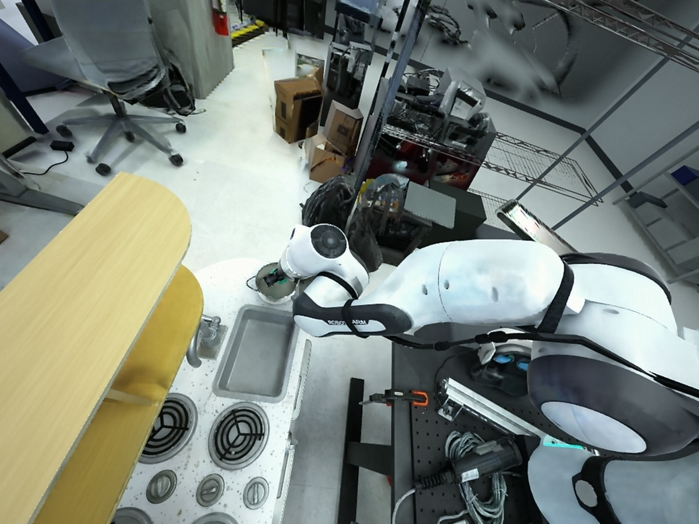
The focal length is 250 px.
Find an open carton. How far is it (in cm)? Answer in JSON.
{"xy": [302, 114], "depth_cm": 210.3}
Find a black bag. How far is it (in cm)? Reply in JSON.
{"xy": [353, 235], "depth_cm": 134.6}
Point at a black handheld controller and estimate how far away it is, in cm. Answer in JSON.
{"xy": [488, 464], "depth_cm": 52.8}
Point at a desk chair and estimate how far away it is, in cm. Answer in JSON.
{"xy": [102, 30], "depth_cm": 130.8}
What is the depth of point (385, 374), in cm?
134.2
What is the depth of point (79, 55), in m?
1.297
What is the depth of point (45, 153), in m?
1.524
